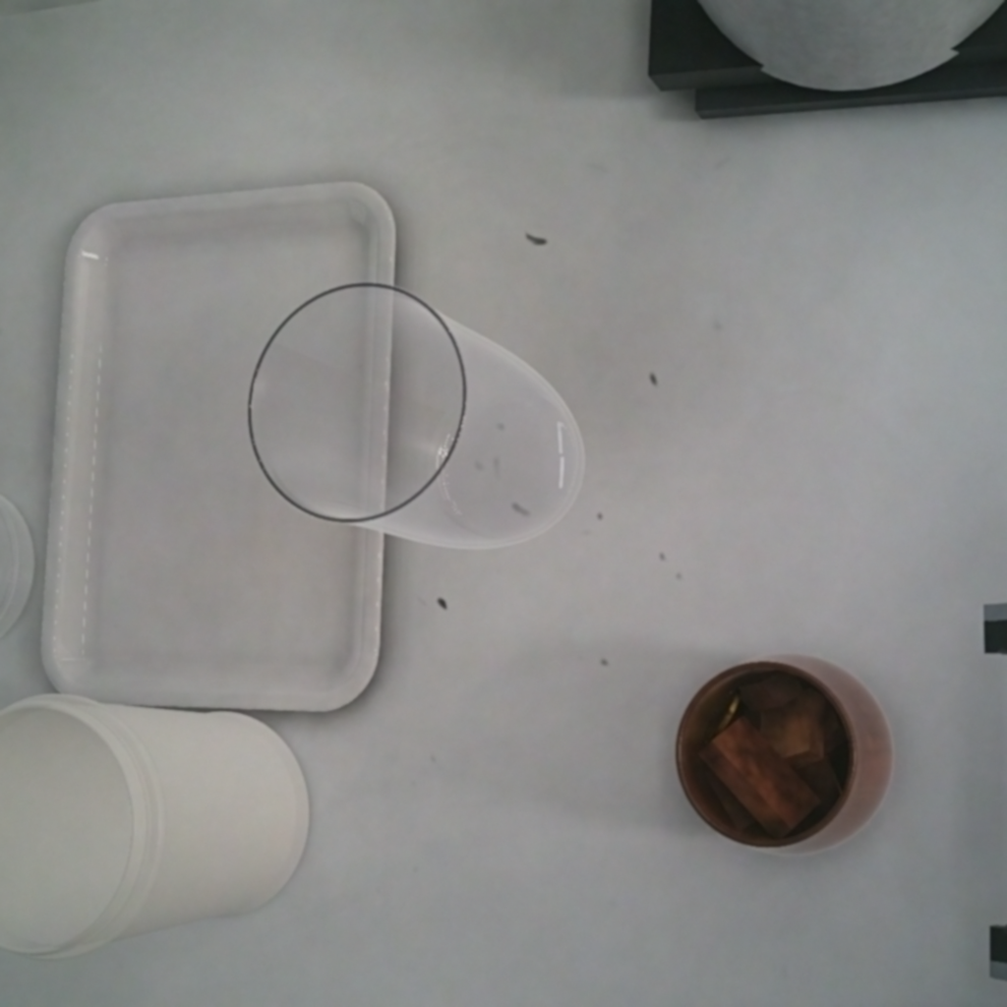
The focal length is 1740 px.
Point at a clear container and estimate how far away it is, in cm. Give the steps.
Location: (388, 397)
Opposite edges: (357, 525), (474, 331)
Apparent size = sqrt((474 - 357)**2 + (525 - 331)**2) = 227 px
Actual size ~ 8.5 cm
Depth = focal length * actual size / apparent size = 1740 * 8.5 / 227 = 65.2 cm
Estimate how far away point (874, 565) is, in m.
0.691
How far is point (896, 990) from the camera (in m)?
0.668
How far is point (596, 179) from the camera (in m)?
0.757
